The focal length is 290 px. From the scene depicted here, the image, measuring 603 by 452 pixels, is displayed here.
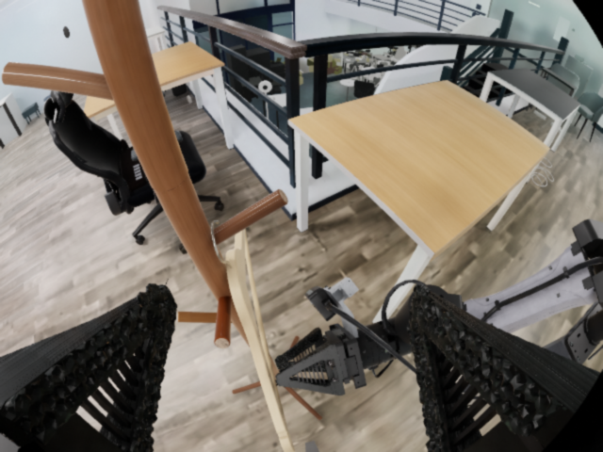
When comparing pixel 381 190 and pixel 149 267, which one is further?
pixel 149 267

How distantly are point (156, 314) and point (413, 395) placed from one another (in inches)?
55.77

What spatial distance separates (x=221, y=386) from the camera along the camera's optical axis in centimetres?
116.5

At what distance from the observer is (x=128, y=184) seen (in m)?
1.266

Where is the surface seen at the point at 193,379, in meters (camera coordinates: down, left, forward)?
(0.745, 0.522, 1.176)

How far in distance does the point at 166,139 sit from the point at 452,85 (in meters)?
1.904

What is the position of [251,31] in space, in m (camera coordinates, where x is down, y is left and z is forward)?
(-1.089, 0.282, 1.326)

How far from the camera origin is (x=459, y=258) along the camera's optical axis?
1589 mm

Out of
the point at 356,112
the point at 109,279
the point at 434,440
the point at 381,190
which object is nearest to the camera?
the point at 434,440

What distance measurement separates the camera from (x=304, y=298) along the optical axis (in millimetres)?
1457

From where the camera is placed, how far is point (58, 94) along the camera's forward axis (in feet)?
2.638

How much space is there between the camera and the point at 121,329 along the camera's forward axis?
67 mm

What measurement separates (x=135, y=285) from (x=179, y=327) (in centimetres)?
41.8

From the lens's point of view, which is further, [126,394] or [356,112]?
[356,112]

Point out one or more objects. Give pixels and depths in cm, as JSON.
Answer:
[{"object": "black office chair", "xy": [60, 121], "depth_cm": 86.4}, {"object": "brown wooden coat rack", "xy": [148, 117], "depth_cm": 15.4}, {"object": "light wooden clothes hanger", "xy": [260, 355], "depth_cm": 32.6}]

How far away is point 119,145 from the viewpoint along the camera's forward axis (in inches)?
56.16

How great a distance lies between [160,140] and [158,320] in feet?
0.426

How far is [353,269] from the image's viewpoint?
156.2cm
